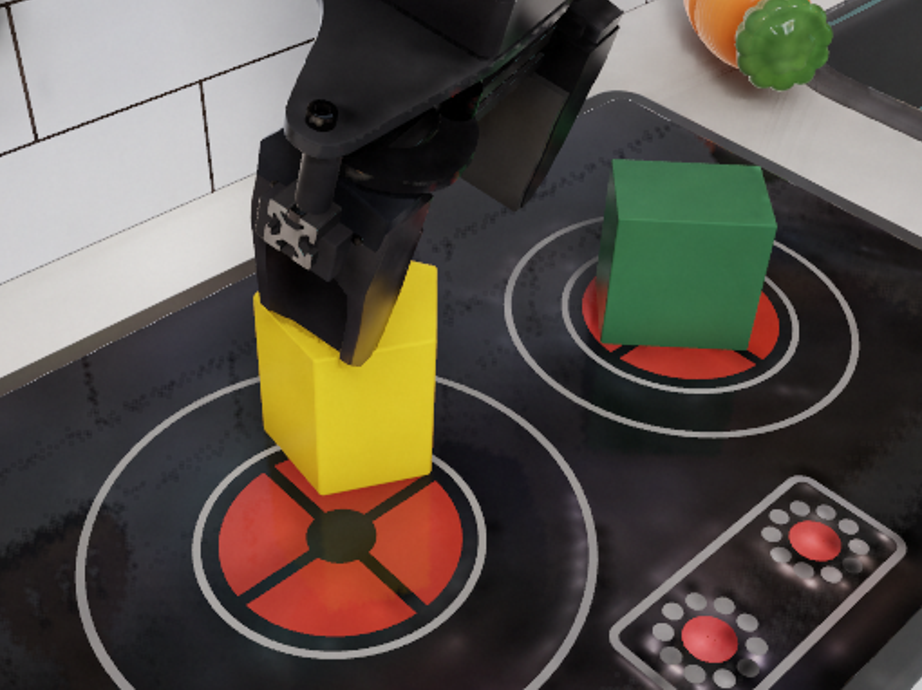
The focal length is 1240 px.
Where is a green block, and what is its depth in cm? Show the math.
Position in the image: (658, 214)
Edge pixels: (681, 346), (690, 162)
Apparent span = sqrt((690 - 681)^2 + (346 - 162)^2) = 184 px
Actual span: about 4.5 cm
Depth = focal length * actual span / apparent span = 1240 * 4.5 / 184 = 30.3 cm
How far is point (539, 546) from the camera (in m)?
0.260
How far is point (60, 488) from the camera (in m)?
0.267
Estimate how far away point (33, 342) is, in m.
0.309
